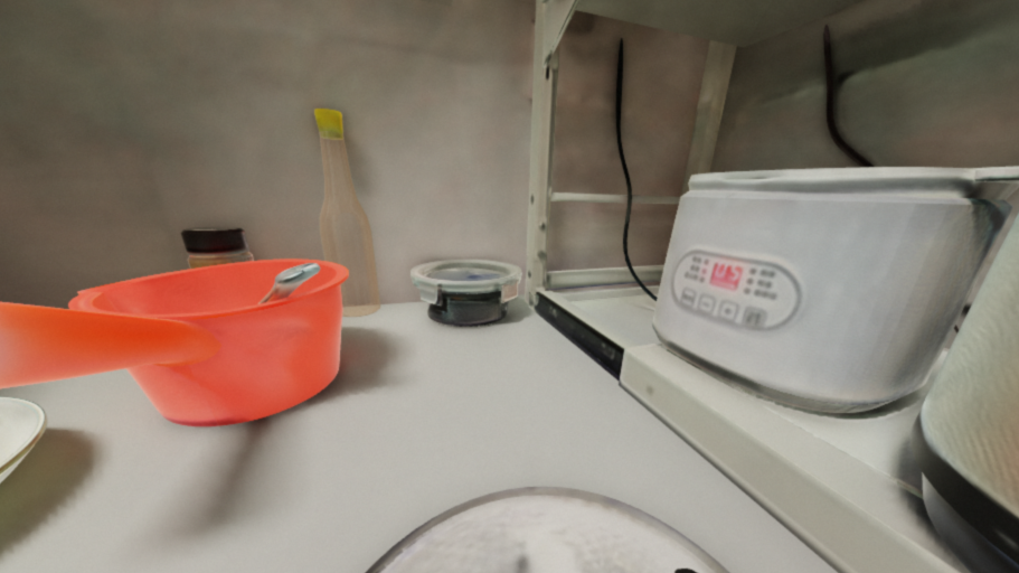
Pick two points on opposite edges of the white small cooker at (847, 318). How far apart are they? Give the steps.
Physical span ≈ 14.5 cm
Edge pixels: (846, 168), (848, 412)
Apparent span = sqrt((848 - 846)^2 + (412 - 168)^2) = 244 px
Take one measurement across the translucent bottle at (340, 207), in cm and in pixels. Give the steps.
Physical span ≈ 22.5 cm
Edge pixels: (328, 130), (359, 316)
Apparent span = sqrt((359 - 328)^2 + (316 - 130)^2) = 189 px
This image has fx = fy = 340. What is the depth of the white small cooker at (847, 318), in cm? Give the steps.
Depth = focal length * physical span / apparent span = 340 * 14.5 / 244 = 20.2 cm
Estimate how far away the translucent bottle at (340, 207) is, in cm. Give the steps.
Depth = focal length * physical span / apparent span = 340 * 22.5 / 189 = 40.5 cm
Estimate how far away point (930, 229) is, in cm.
17.3
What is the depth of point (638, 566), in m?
0.13
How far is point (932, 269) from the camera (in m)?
0.18
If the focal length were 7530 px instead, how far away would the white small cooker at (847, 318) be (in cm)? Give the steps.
Depth = focal length * physical span / apparent span = 7530 * 14.5 / 244 = 447.5 cm
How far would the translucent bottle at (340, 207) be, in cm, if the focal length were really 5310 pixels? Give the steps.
Depth = focal length * physical span / apparent span = 5310 * 22.5 / 189 = 632.1 cm
